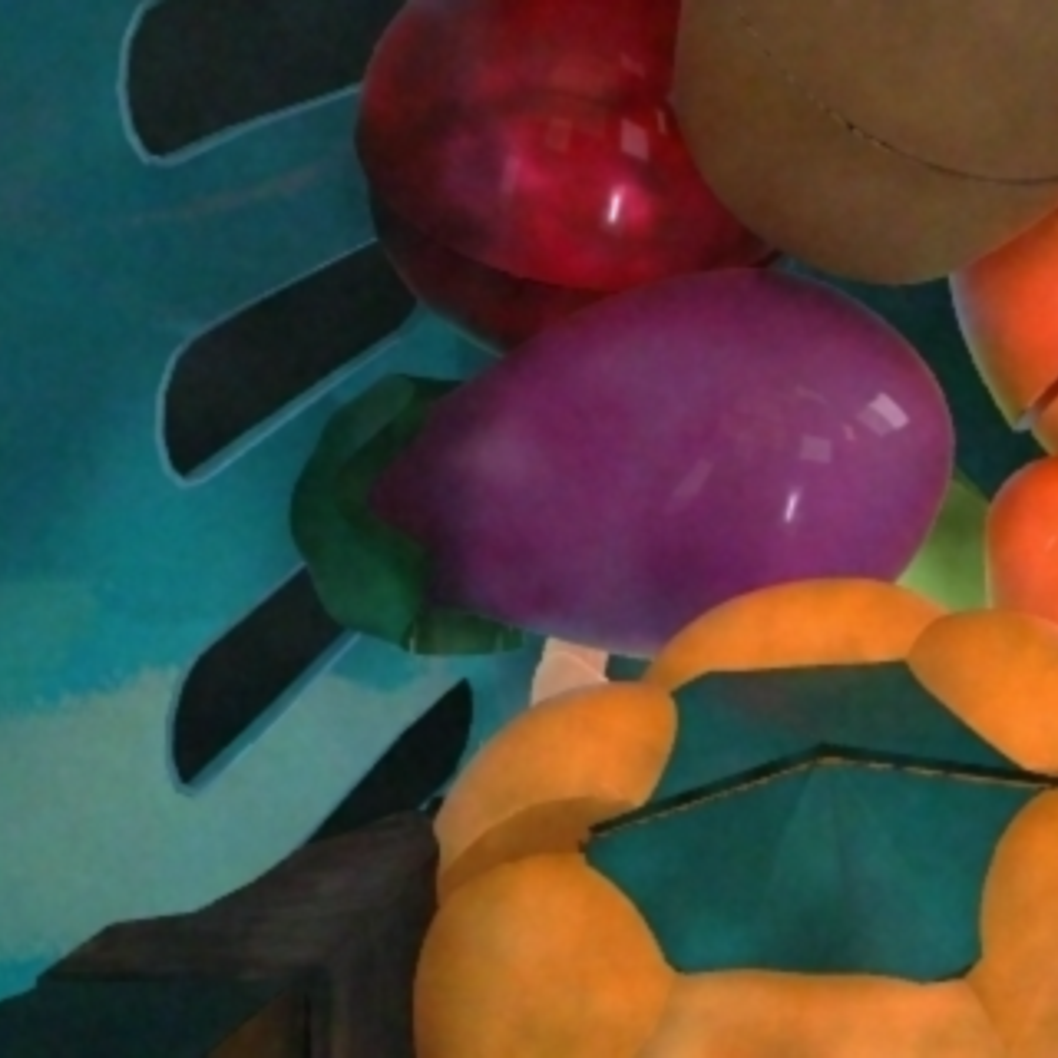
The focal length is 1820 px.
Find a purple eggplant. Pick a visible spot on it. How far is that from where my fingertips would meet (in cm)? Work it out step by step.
Where the fingertips would meet: pixel (824, 876), depth ≈ 11.7 cm
Purple eggplant: pixel (801, 454), depth ≈ 17.3 cm
Ahead = object depth - fingertip depth = 17.3 - 11.7 = 5.6 cm
Right of the fingertips ≈ -0.1 cm
Down from the fingertips ≈ -2.9 cm
Distance = sqrt(ahead^2 + right^2 + down^2) = sqrt(5.6^2 + (-0.1)^2 + (-2.9)^2) = 6.3 cm
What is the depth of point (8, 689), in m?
0.149
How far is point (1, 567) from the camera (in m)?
0.146
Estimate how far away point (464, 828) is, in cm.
10.6
